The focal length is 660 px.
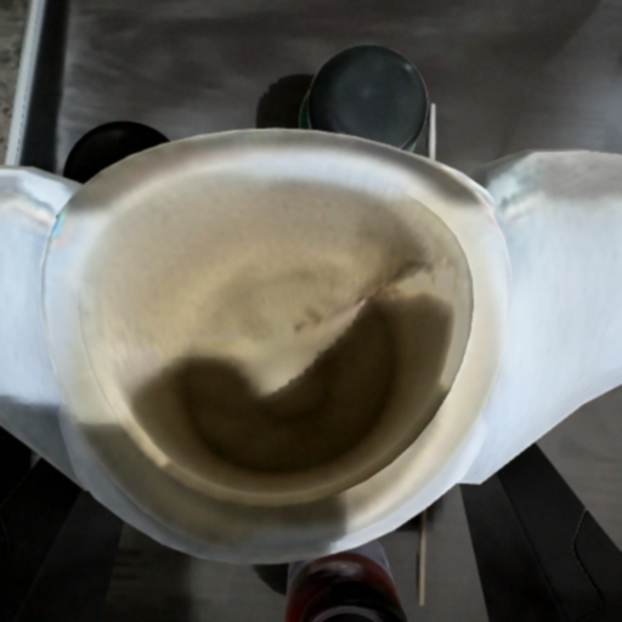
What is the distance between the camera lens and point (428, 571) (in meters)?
0.24

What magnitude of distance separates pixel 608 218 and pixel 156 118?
193 millimetres

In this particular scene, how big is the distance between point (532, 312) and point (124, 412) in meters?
0.04

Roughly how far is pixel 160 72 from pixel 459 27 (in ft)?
0.35

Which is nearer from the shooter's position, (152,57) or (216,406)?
(216,406)

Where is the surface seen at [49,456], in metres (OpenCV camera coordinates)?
(-0.032, 0.018, 0.082)

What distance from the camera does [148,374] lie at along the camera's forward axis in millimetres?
83

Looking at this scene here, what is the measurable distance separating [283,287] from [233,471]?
2.6 cm

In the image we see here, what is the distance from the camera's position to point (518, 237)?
0.07 metres

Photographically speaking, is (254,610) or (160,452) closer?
(160,452)

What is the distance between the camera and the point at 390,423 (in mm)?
88

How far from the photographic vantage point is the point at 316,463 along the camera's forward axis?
0.10 metres

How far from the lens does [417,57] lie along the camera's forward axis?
0.23 meters

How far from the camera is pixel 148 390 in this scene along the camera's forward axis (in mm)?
83

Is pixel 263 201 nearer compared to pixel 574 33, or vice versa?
pixel 263 201

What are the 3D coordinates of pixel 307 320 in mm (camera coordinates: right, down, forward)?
(0, 1, 97)

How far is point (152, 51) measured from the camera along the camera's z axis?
0.23m
